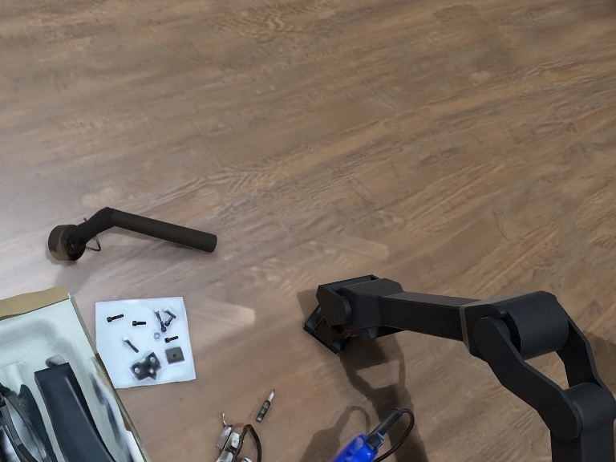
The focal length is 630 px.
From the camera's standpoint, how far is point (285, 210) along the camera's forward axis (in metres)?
0.994

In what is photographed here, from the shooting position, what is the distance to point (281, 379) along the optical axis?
0.841 metres

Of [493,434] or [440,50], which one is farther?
[440,50]

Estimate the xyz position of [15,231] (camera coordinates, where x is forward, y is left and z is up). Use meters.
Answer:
(0.833, 0.386, -0.001)

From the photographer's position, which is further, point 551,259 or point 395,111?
point 395,111

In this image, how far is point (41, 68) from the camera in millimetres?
989

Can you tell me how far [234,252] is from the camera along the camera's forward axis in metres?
0.924

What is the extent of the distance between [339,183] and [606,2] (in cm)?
115.5

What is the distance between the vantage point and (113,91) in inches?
39.79

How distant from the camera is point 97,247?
858mm

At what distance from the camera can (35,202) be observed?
0.864 metres

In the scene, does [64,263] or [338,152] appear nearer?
[64,263]

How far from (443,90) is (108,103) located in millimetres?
664

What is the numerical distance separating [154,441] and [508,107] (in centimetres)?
98.0

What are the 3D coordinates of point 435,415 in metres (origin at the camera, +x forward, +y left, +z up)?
(0.887, -0.179, -0.259)

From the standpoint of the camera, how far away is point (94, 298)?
2.684 ft

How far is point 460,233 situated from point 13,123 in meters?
0.732
